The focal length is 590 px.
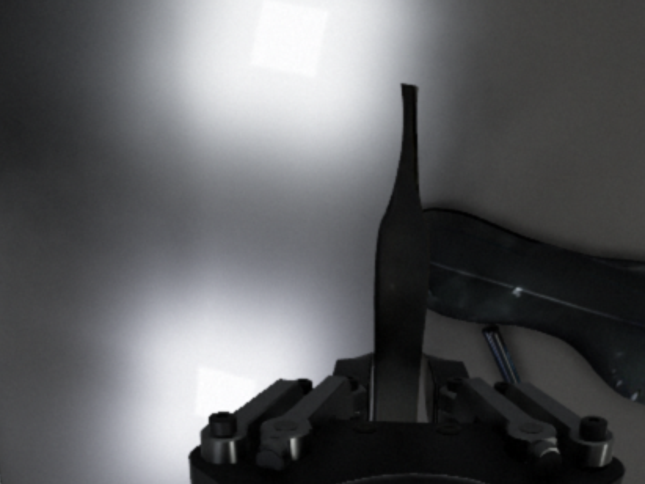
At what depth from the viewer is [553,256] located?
0.314 meters

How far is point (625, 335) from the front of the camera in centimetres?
32.2

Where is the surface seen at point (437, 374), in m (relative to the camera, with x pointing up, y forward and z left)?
(-0.042, 0.180, -0.035)

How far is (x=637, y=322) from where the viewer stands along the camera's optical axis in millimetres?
319

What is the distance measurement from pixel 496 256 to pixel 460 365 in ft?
0.470

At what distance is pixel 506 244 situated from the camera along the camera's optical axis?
315mm

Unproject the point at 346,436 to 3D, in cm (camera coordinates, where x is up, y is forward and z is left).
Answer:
(-4.4, 13.1, -0.5)

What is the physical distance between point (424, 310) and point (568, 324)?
15.1 centimetres

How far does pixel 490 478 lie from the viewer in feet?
0.358

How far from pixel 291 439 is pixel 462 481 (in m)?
0.041

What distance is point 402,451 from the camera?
0.123 meters

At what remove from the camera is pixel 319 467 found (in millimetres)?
115

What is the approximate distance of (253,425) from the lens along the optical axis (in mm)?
125

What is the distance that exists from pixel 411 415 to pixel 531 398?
10.5 cm
